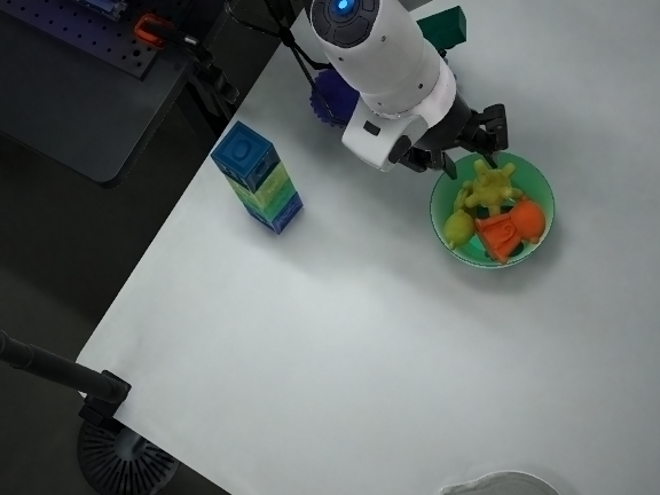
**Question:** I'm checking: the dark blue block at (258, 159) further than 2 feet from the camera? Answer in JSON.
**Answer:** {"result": true}

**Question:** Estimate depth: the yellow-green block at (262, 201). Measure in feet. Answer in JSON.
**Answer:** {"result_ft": 3.9}

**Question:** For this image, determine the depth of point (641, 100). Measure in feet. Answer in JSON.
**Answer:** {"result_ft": 4.3}

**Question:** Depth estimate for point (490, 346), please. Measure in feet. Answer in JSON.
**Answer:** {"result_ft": 4.1}

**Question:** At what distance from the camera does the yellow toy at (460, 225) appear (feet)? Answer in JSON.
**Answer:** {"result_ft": 4.0}

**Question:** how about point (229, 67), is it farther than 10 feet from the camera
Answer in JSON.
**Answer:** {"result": false}

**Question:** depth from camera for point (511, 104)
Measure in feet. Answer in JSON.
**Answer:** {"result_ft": 4.4}

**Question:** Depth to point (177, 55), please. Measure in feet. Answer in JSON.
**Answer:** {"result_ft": 4.3}

